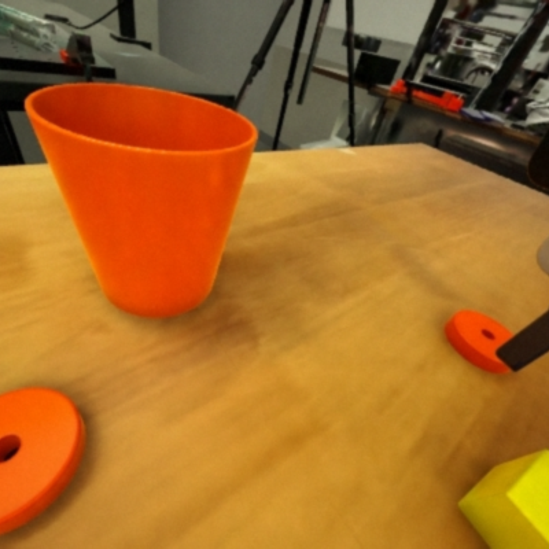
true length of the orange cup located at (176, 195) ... 8.7 centimetres
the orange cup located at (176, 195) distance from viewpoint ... 9.0 centimetres
